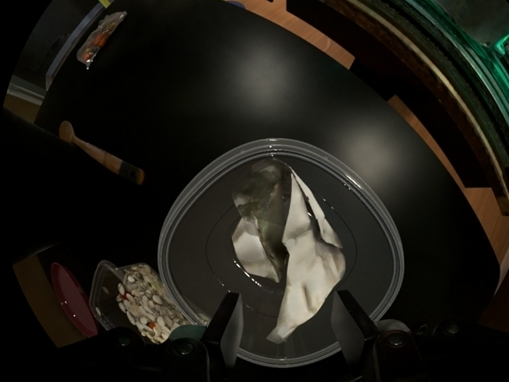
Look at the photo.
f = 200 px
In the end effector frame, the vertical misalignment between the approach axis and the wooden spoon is 7.0 cm up.
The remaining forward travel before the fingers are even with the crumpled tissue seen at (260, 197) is 7.6 cm.
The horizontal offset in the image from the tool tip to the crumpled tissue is 1.9 cm to the left.
